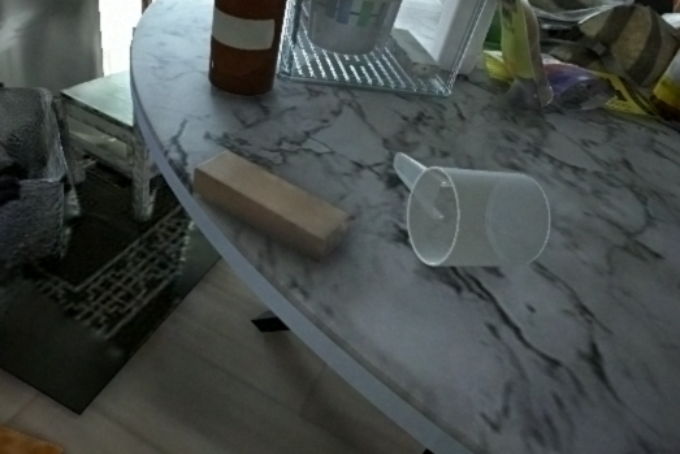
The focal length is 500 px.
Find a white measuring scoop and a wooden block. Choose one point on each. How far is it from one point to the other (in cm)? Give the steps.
White measuring scoop: pixel (470, 212), depth ≈ 21.0 cm
Wooden block: pixel (317, 230), depth ≈ 22.1 cm
Offset in the image plane ≈ 6.4 cm
Depth offset = 22.1 − 21.0 = 1.1 cm
Distance = √(offset in the image plane² + depth offset²) = √(6.4² + 1.1²) = 6.5 cm
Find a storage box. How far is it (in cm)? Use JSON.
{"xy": [3, 210], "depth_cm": 99.2}
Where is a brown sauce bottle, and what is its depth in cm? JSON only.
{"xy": [252, 22], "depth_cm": 32.3}
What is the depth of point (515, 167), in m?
0.337
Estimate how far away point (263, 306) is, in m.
1.175
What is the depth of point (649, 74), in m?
0.537
